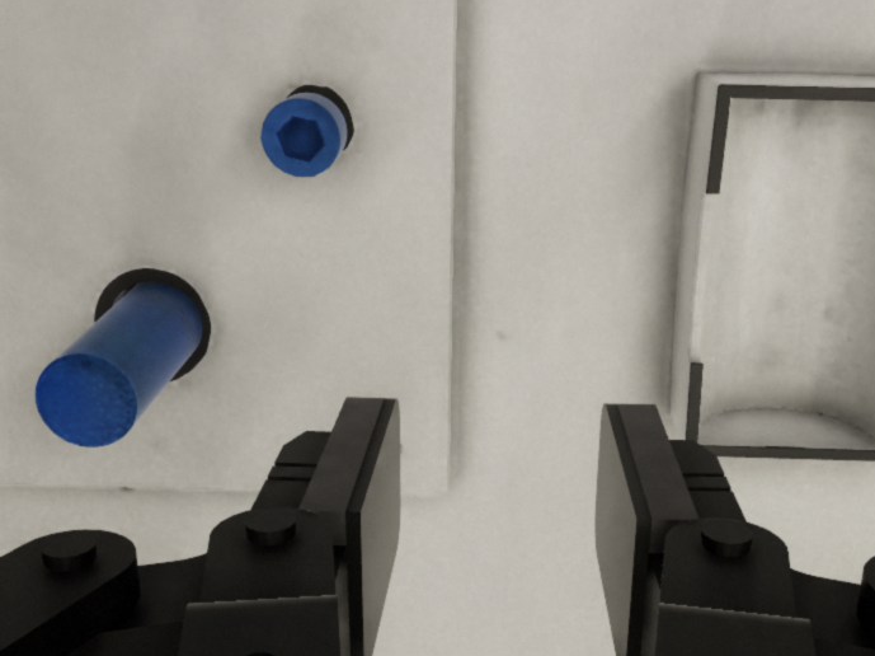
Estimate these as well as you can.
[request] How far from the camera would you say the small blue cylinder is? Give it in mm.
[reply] 194mm
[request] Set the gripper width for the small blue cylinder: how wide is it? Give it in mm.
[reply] 14mm
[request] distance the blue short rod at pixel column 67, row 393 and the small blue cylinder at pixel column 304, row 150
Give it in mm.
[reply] 55mm
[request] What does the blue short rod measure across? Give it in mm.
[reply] 16mm
